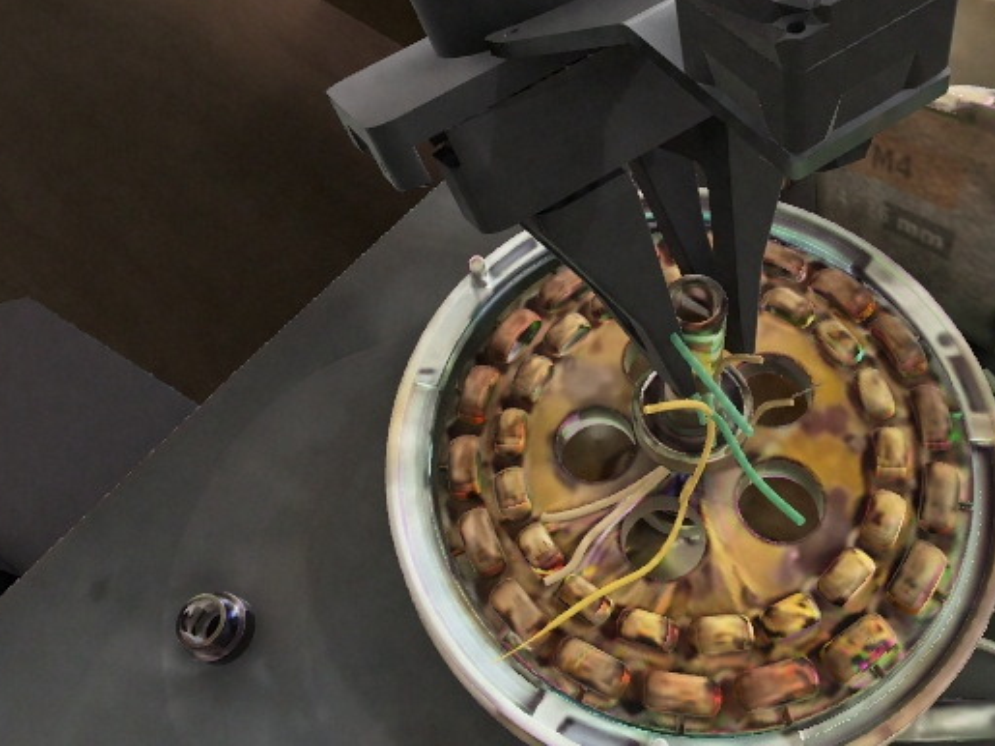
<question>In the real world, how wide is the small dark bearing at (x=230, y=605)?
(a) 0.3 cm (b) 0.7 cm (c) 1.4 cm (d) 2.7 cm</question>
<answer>(d)</answer>
